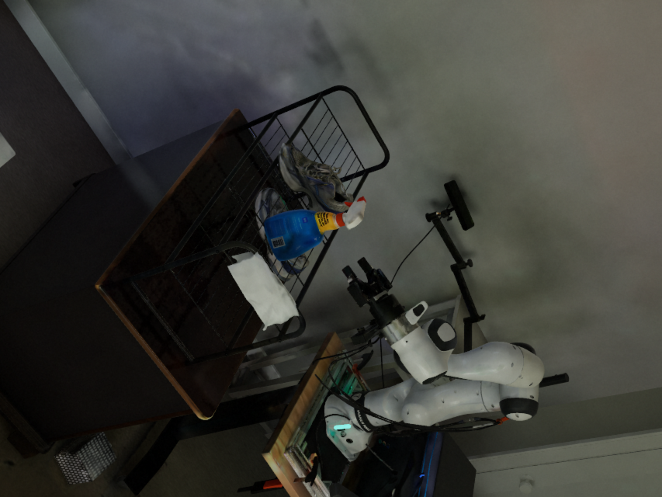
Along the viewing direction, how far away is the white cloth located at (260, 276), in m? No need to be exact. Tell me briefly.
Approximately 2.1 metres.
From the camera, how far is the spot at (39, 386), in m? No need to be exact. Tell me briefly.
Its depth is about 2.6 metres.
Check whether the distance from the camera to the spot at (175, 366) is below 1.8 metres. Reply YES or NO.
NO
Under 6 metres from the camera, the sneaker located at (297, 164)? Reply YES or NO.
YES
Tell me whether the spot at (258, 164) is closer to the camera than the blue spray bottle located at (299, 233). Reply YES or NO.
NO
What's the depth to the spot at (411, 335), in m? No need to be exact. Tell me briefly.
2.2 metres or so.
